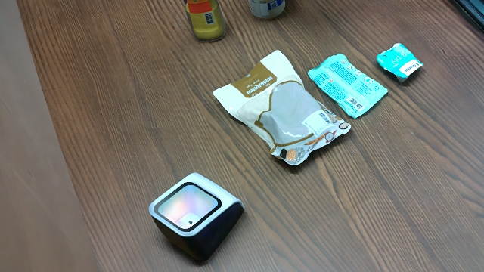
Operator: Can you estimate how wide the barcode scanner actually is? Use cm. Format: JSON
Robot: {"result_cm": 11.1}
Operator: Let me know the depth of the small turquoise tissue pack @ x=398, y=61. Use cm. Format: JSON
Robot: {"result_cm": 103.5}
